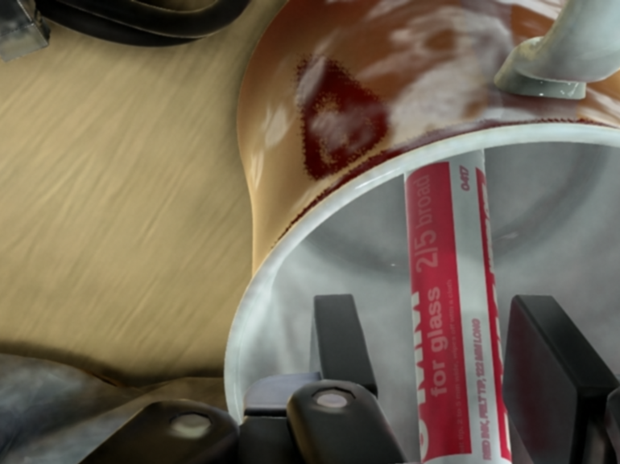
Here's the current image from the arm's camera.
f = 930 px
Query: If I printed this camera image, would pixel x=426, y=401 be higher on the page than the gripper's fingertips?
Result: No.
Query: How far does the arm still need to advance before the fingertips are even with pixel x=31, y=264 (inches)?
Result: 3.4 in forward.
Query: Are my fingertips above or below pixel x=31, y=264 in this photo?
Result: Below.
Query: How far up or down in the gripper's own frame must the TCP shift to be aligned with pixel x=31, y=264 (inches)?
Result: 0.7 in down.
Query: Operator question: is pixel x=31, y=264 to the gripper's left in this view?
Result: Yes.
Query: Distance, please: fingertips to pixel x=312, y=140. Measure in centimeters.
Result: Approximately 4.2 cm.
